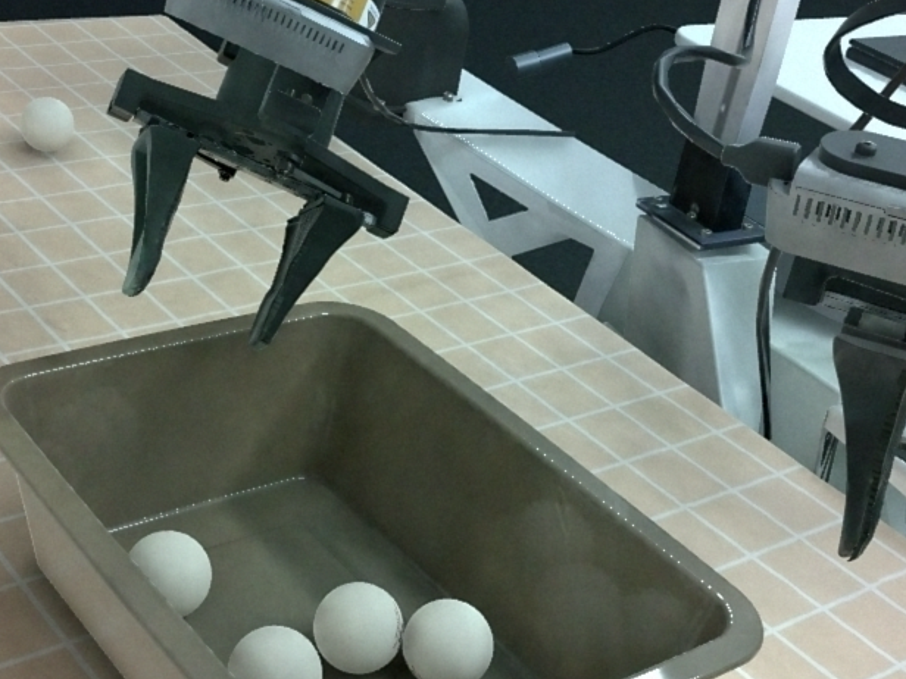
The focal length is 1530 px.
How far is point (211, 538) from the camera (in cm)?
76.0
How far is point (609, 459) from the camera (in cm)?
88.0
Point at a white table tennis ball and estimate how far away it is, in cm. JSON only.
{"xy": [366, 613], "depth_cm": 66.5}
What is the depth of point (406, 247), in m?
1.092
